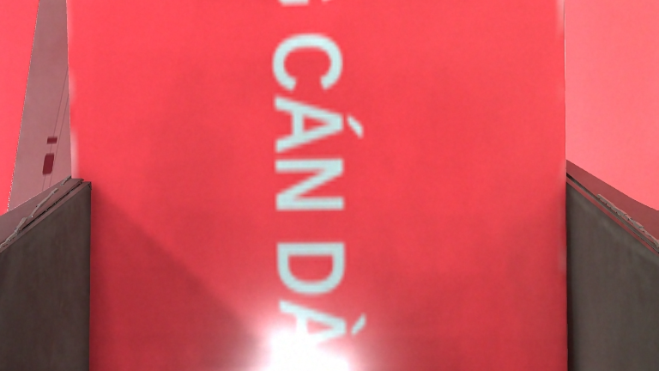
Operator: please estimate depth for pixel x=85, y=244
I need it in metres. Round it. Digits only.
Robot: 0.13
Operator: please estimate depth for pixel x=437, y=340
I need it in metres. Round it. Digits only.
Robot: 0.13
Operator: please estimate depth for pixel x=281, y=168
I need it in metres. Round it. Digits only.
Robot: 0.13
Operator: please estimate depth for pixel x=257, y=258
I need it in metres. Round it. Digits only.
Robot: 0.13
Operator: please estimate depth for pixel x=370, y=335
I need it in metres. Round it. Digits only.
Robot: 0.13
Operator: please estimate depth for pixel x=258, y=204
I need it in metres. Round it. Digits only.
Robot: 0.13
